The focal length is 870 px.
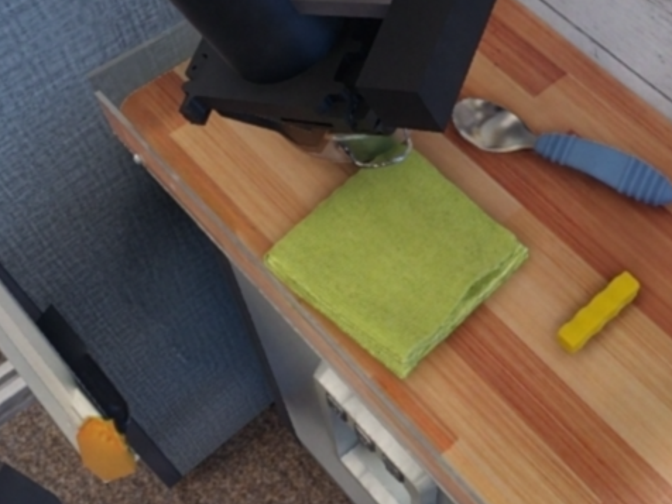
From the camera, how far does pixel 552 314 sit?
0.44 metres

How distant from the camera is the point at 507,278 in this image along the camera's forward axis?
45.5 cm

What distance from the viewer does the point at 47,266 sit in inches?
24.74

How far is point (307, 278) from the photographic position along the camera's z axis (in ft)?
1.50

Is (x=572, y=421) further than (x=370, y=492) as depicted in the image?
No

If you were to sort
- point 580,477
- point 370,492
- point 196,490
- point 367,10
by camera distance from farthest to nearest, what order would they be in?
point 196,490
point 370,492
point 580,477
point 367,10

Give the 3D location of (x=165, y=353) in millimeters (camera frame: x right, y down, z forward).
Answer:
(-149, 91, 790)

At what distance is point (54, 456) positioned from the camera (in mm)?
981

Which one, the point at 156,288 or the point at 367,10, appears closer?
the point at 367,10

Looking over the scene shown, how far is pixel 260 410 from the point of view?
98.2cm

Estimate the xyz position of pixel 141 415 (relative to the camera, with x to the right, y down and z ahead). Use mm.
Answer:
(-178, 153, 826)

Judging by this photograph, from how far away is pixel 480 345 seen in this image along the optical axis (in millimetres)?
439

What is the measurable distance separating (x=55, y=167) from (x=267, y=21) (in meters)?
0.28

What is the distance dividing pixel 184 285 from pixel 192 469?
30.0 centimetres

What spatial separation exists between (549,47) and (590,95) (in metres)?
0.04

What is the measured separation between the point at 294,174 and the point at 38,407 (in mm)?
636

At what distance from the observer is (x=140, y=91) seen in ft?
1.77
